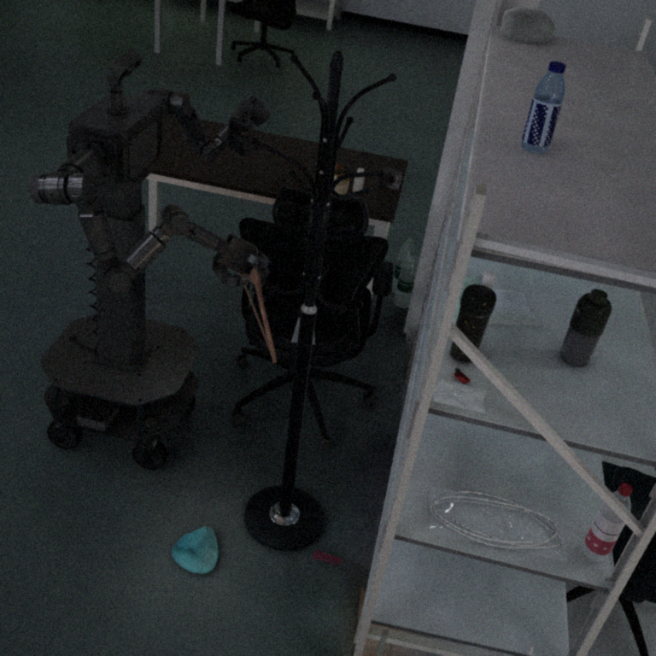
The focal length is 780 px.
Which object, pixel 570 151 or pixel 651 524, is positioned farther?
pixel 570 151

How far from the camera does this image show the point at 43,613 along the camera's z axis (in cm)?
254.3

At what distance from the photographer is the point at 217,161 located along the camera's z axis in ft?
12.199

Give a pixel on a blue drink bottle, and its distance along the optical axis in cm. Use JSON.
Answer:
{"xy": [545, 100], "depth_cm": 194.2}

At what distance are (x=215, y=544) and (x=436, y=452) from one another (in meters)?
0.989

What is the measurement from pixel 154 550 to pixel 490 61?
6.890 ft

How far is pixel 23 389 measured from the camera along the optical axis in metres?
3.395

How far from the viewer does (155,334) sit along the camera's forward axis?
3.181 metres

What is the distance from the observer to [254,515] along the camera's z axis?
295.7 cm

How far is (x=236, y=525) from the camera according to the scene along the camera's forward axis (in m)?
2.943

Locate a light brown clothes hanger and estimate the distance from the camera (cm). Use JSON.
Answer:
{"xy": [253, 277], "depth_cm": 231.3}

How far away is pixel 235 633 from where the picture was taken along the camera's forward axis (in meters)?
2.578

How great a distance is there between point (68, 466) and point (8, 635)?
2.429 feet

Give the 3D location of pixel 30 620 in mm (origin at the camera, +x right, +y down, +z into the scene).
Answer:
(-964, 947, 2517)

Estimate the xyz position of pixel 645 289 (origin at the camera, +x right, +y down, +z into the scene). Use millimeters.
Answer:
(626, -75, 1534)

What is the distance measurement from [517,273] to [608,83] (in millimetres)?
819

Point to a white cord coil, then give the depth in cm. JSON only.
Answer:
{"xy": [527, 522], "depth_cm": 207.5}

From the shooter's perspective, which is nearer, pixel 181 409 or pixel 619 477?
pixel 619 477

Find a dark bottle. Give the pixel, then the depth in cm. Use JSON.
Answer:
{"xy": [588, 312], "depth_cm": 192.1}

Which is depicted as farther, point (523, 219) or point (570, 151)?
point (570, 151)

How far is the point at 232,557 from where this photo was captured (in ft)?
9.263
